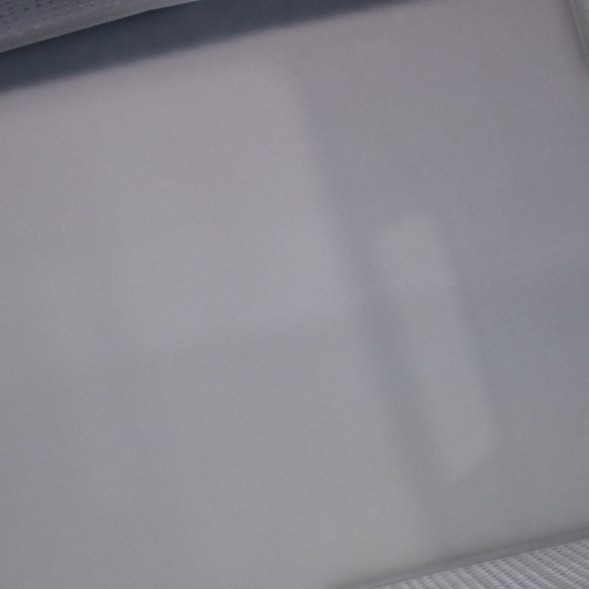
<question>i need the depth for the spot at (527, 216)
A: 37 centimetres
B: 64 centimetres
C: 12 centimetres
D: 21 centimetres</question>
<answer>B</answer>
<question>Tell me the distance from the camera to the spot at (102, 24).
A: 42 centimetres
B: 102 centimetres
C: 66 centimetres</question>
<answer>C</answer>
<question>Distance of the spot at (136, 249) relative to the spot at (136, 130)?
A: 5 centimetres
B: 17 centimetres
C: 8 centimetres
D: 11 centimetres</question>
<answer>A</answer>
